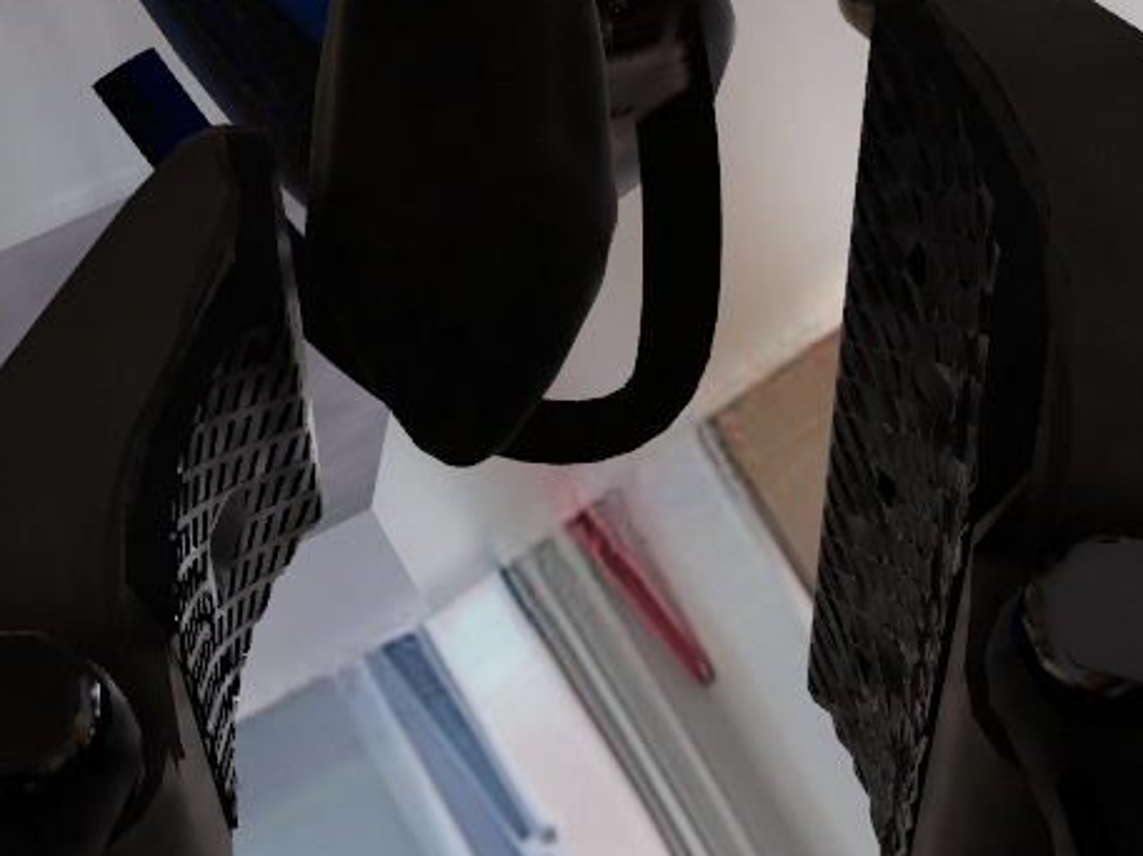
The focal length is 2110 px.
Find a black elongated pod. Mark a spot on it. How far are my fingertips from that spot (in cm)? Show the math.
Where the fingertips would meet: pixel (571, 153), depth ≈ 13.4 cm
Black elongated pod: pixel (406, 224), depth ≈ 12.0 cm
Ahead = object depth − fingertip depth = 12.0 − 13.4 = -1.4 cm
Right of the fingertips ≈ -0.9 cm
Down from the fingertips ≈ 0.6 cm
Distance = √(ahead² + right² + down²) = √((-1.4)² + (-0.9)² + 0.6²) = 1.8 cm
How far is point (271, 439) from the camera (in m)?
0.118
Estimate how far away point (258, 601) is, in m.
0.124
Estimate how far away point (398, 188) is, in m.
0.121
